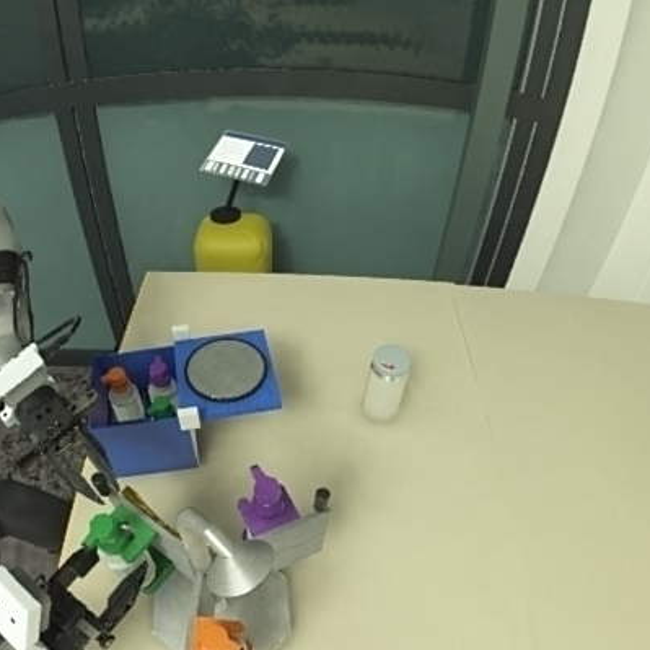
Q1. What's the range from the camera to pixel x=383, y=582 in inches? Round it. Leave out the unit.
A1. 22

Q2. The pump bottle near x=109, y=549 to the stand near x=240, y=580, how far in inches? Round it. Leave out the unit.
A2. 6

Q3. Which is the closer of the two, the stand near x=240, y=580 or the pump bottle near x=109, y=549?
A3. stand

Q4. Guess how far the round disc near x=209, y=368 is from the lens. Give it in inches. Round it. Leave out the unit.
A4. 24

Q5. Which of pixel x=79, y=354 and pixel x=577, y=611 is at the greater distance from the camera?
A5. pixel x=79, y=354

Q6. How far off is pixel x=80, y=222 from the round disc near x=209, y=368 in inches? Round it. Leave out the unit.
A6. 39

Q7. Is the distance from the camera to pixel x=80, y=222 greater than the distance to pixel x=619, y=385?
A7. Yes.

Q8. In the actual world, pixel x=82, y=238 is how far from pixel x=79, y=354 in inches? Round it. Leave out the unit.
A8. 20

